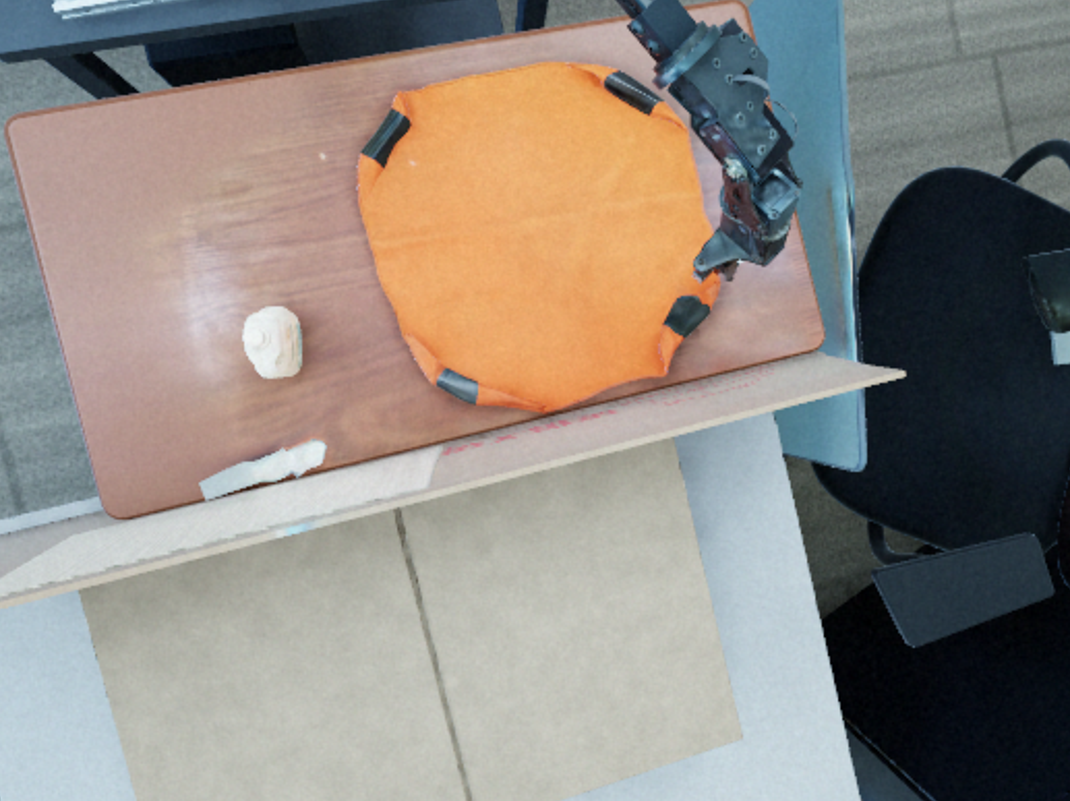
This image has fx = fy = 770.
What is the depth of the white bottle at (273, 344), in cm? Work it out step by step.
Real span ≈ 5.7 cm
Opposite edges: (273, 306), (273, 376)
Span in pixels = 376 − 306 = 70 px
Depth = focal length × real span / span in pixels = 770 × 5.7 / 70 = 62.7 cm
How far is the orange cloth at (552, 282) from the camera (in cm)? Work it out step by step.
Real span ≈ 30.8 cm
Opposite edges: (499, 70), (582, 401)
Span in pixels = √((582 − 499)² + (401 − 70)²) = 341 px
Depth = focal length × real span / span in pixels = 770 × 30.8 / 341 = 69.5 cm
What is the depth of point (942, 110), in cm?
160.9
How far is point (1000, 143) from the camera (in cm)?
163.6
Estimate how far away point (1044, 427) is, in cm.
103.8
